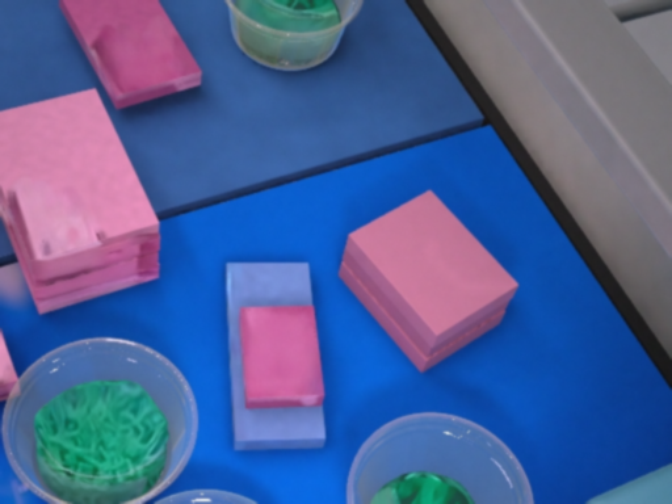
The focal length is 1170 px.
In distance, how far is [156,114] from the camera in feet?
3.57

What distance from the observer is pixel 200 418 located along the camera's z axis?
918 mm

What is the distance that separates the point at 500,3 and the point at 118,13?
695 mm

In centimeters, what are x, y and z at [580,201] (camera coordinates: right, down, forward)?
(23.2, -4.8, 110.9)

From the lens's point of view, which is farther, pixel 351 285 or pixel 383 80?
pixel 383 80

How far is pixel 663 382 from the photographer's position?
3.275ft

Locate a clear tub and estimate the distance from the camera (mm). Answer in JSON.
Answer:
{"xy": [72, 361], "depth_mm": 884}

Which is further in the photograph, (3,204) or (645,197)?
(3,204)

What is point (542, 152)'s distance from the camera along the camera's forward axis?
1.15 metres

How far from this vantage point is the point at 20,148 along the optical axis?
0.94 m

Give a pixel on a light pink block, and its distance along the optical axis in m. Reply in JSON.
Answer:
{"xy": [51, 173], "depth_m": 0.930}

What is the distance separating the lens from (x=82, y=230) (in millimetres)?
903

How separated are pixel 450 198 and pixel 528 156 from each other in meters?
0.10

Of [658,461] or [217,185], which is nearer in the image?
[658,461]

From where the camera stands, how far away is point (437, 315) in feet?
3.05

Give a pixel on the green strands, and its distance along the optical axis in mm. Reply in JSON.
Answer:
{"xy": [145, 427], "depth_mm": 872}

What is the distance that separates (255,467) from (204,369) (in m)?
0.09

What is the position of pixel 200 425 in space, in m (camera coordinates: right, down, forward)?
(-0.106, 0.136, 0.914)

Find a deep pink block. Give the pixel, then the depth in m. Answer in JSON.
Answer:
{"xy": [142, 33], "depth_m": 1.094}

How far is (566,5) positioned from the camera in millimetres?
469

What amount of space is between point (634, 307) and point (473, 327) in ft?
0.55
